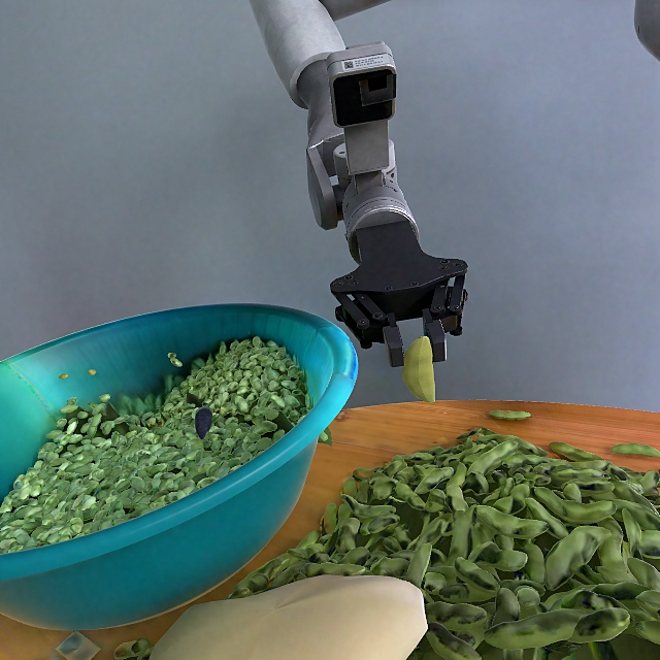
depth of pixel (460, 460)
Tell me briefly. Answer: It's about 432 mm away.
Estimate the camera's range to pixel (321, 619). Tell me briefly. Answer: Roughly 257 mm from the viewpoint.
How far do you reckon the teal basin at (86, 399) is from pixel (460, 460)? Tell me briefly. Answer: roughly 438 mm
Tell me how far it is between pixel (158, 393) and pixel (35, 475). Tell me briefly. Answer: ~163 mm
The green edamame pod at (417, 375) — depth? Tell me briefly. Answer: It's roughly 285 mm from the lens.
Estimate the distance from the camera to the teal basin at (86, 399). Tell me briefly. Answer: The depth is 595 mm.
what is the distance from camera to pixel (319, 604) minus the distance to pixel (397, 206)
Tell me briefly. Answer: About -122 mm.
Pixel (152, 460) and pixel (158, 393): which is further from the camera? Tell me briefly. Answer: Pixel (158, 393).
